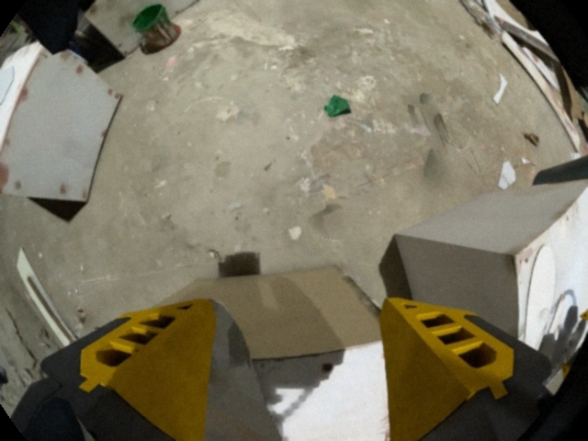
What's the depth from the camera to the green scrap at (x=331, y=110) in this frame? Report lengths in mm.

Roughly 465 millimeters from the viewpoint.

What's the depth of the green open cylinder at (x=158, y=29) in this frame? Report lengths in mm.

Roughly 401 millimeters from the viewpoint.

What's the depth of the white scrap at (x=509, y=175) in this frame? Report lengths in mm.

Roughly 473 millimeters from the viewpoint.

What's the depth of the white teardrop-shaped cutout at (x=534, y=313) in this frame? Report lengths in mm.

Roughly 154 millimeters from the viewpoint.

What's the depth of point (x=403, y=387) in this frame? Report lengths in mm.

Roughly 57 millimeters from the viewpoint.

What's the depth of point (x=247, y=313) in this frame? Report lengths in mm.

Roughly 264 millimeters from the viewpoint.

